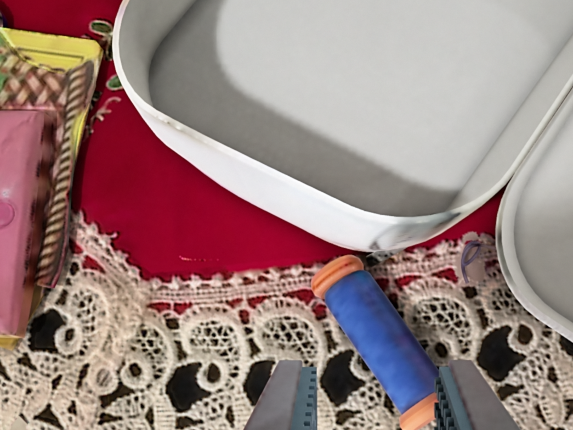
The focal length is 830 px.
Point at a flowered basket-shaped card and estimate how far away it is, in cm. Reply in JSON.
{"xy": [30, 90], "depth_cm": 31.3}
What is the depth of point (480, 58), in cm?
29.5
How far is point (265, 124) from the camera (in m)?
0.300
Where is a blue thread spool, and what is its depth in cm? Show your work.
Location: (338, 289)
Opposite edges: (331, 262), (433, 420)
Apparent size = √((433 - 331)² + (420 - 262)²) = 188 px
True size ≈ 5.9 cm
Depth = focal length × true size / apparent size = 830 × 5.9 / 188 = 26.0 cm
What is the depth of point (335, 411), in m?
0.274
